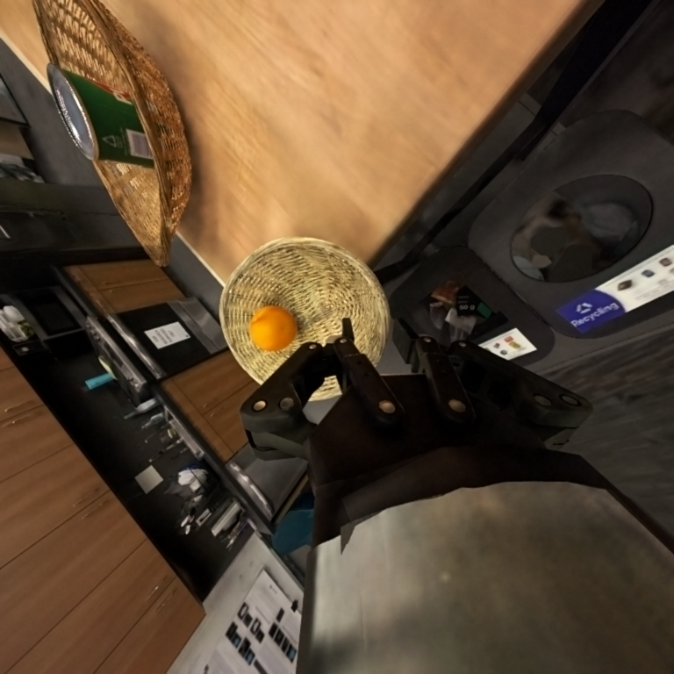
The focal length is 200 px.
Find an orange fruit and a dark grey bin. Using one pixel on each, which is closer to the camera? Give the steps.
Orange fruit: pixel (272, 319), depth ≈ 22.1 cm
Dark grey bin: pixel (515, 347), depth ≈ 53.2 cm
Depths: 22.1 < 53.2
Answer: orange fruit
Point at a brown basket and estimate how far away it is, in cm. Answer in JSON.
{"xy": [137, 89], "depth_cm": 17.4}
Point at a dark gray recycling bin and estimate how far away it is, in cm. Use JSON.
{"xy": [586, 231], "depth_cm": 61.1}
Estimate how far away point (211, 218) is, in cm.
27.5
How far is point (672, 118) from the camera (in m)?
0.576
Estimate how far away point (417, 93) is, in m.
0.129
